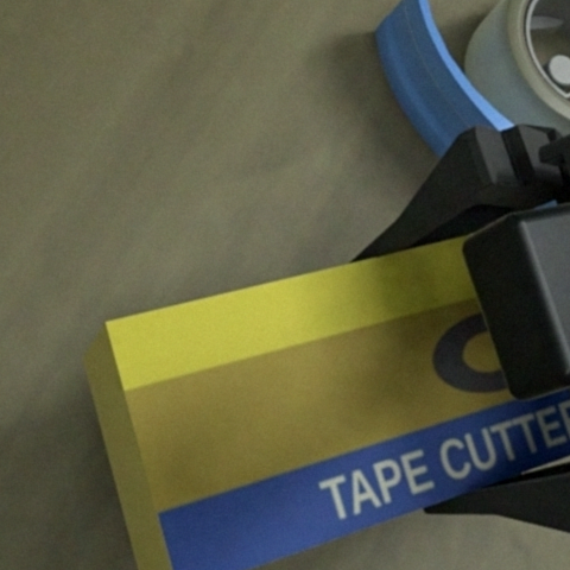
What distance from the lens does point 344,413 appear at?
14.39 inches

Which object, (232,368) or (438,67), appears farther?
(438,67)

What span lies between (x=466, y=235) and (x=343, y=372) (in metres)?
0.072

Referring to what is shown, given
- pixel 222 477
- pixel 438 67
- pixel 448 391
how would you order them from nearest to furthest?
pixel 222 477 < pixel 448 391 < pixel 438 67

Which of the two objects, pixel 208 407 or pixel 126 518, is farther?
pixel 126 518

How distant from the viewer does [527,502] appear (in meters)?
0.343

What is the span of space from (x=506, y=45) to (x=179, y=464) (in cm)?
27.8

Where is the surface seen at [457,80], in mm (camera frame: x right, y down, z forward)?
(78, -93, 500)

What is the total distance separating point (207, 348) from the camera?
0.358 meters

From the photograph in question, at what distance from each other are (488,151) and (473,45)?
23.2cm

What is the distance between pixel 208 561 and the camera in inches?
13.44

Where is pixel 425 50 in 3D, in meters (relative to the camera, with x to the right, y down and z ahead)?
(0.065, -0.108, 0.510)

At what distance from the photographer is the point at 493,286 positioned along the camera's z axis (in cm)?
26.2

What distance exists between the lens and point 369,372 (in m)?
0.372

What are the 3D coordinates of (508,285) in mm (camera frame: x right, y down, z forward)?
(52, 0, 258)

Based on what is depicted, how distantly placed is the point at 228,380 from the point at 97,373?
1.98 inches

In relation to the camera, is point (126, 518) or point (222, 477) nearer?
point (222, 477)

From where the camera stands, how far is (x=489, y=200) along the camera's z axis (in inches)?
14.11

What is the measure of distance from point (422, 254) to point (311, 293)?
44 millimetres

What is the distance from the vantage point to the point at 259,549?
34.6 cm

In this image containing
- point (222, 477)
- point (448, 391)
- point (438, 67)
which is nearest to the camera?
point (222, 477)

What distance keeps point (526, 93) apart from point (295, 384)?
22.7 cm

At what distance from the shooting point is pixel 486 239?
0.858 ft
